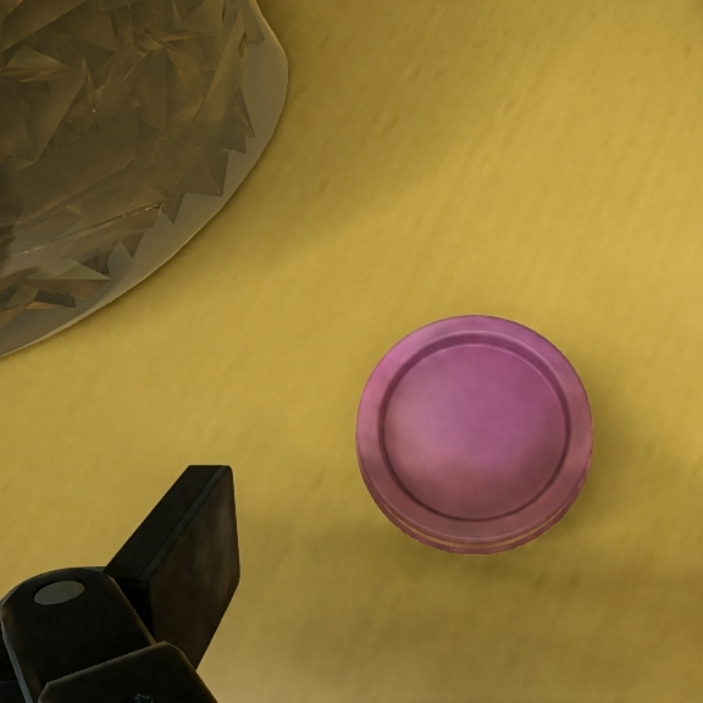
| point (x=438, y=662) vertical offset from gripper line, tool frame (meters) | 0.06 down |
| point (x=438, y=662) forward offset from the gripper tips along the gripper's axis (meters) | 0.04 |
| end effector to point (x=535, y=354) axial (meters) | 0.03 |
| point (x=535, y=354) left-right relation to gripper | right |
